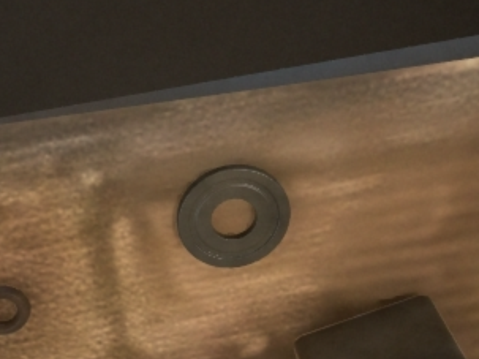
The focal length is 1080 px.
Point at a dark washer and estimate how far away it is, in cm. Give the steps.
Pixel: (239, 177)
Edge pixels: (182, 241), (284, 190)
Apparent size = sqrt((284 - 182)^2 + (241 - 190)^2) = 114 px
Physical size ≈ 2.8 cm
Depth = focal length * physical size / apparent size = 1080 * 2.8 / 114 = 26.5 cm
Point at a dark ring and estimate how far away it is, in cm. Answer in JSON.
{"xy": [21, 306], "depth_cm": 26.9}
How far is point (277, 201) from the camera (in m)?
0.261
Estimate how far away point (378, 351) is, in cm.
26.8
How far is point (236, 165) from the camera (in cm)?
25.7
